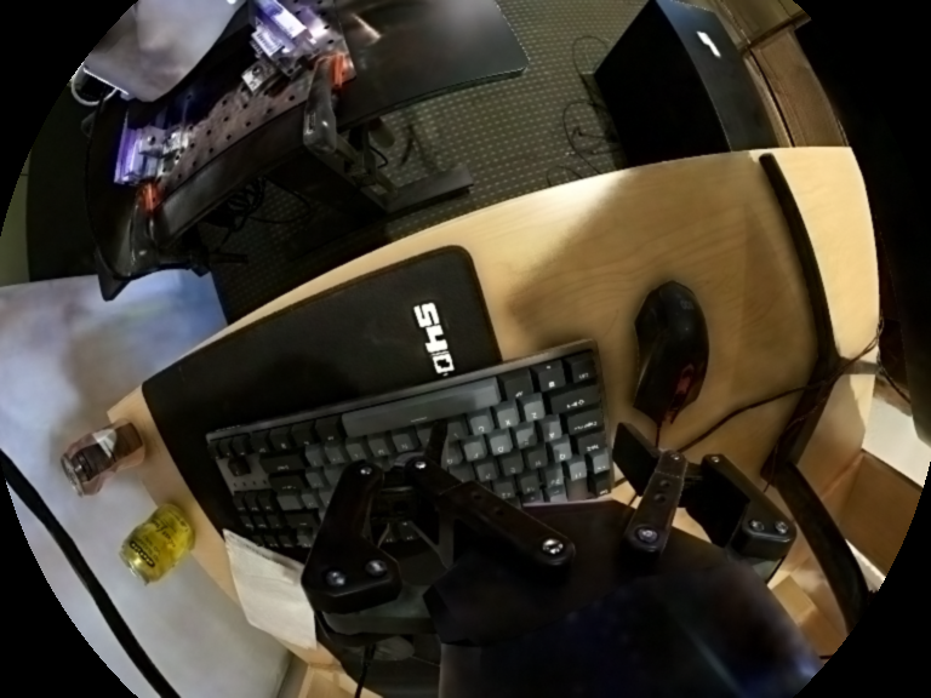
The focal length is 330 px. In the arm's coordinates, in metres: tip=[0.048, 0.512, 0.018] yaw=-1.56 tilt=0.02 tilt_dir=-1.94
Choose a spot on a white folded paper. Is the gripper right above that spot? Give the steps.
White folded paper: at (252, 576)
Where the gripper would land: (516, 392)
Gap right in the image ≈ -0.314 m
Gap up in the image ≈ -0.298 m
Image right, in the arm's axes = (cos(yaw), sin(yaw)) = (cos(-1.56), sin(-1.56)) = (0.011, -1.000)
Image up, in the arm's axes = (-sin(yaw), cos(yaw)) = (1.000, 0.011)
Move = gap right × image right + gap up × image up = -0.314 × (0.011, -1.000) + (-0.298) × (1.000, 0.011) = (-0.301, 0.311) m
Goal = tip + move = (0.048, 0.512) + (-0.301, 0.311) = (-0.253, 0.823) m
Distance to move = √((-0.301)² + 0.311²) = 0.433 m
Lined up (within 0.02 m)? 0.433 ≥ 0.02, so no
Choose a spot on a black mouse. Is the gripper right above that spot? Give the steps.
Black mouse: at (661, 347)
Where the gripper would land: (516, 392)
Gap right in the image ≈ 0.110 m
Gap up in the image ≈ 0.035 m
Image right, in the arm's axes = (cos(yaw), sin(yaw)) = (cos(-1.56), sin(-1.56)) = (0.011, -1.000)
Image up, in the arm's axes = (-sin(yaw), cos(yaw)) = (1.000, 0.011)
Move = gap right × image right + gap up × image up = 0.110 × (0.011, -1.000) + 0.035 × (1.000, 0.011) = (0.036, -0.110) m
Goal = tip + move = (0.048, 0.512) + (0.036, -0.110) = (0.084, 0.402) m
Distance to move = √(0.036² + (-0.110)²) = 0.116 m
Lined up (within 0.02 m)? 0.116 ≥ 0.02, so no
